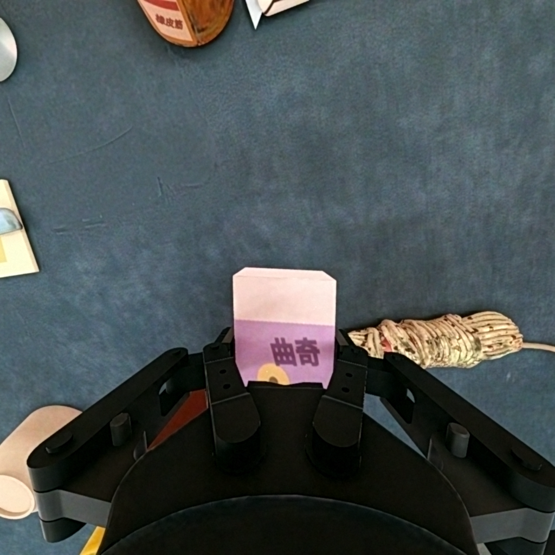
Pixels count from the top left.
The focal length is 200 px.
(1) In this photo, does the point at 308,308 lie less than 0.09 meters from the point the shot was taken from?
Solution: no
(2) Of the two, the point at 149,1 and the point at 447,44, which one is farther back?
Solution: point at 447,44
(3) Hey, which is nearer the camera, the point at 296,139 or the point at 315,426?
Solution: point at 315,426
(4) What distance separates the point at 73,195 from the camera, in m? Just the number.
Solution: 0.208
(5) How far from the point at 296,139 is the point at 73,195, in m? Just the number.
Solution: 0.235
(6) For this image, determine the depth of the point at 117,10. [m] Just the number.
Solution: 0.180
